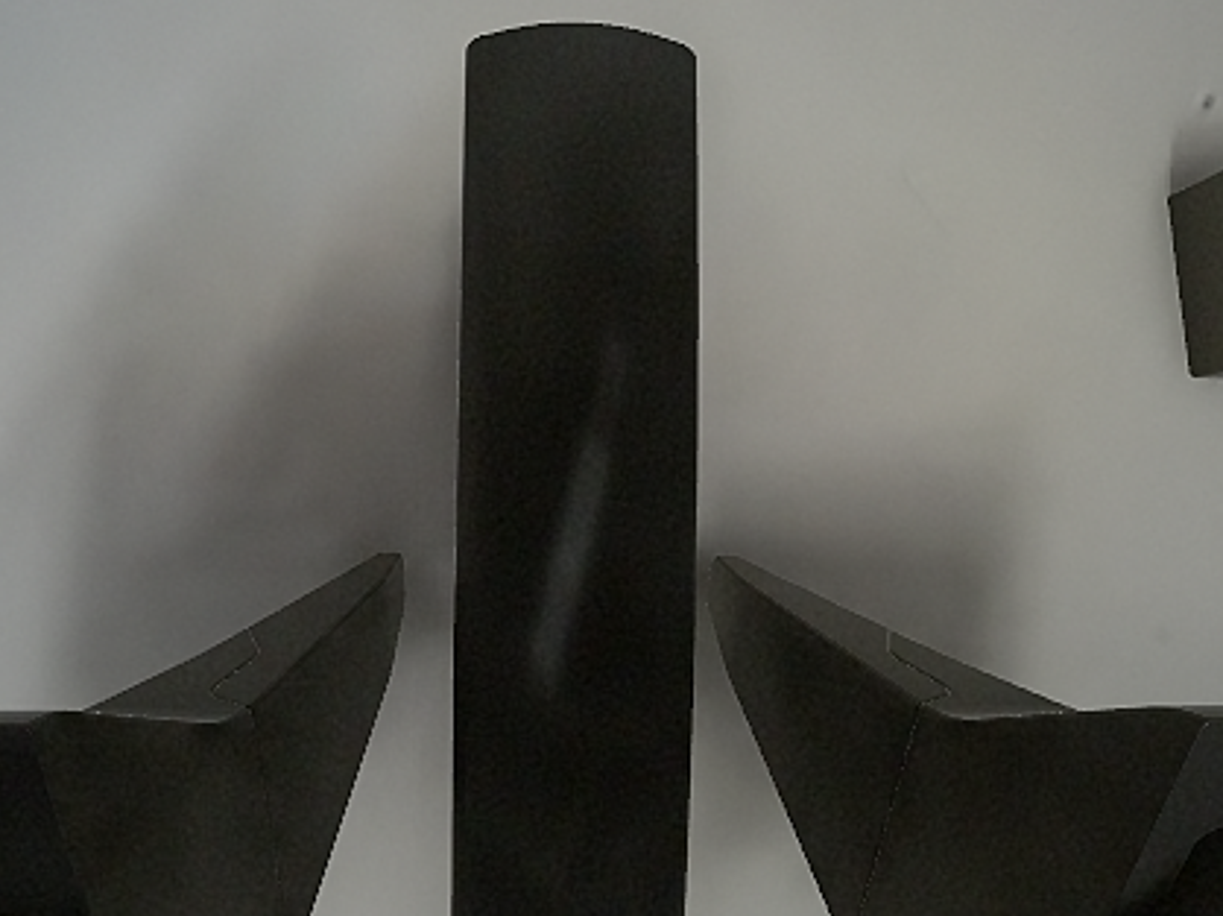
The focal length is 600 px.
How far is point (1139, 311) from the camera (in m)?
0.13
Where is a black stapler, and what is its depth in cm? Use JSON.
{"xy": [604, 727], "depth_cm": 7.2}
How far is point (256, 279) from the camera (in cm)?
12.5
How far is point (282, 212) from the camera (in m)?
0.13
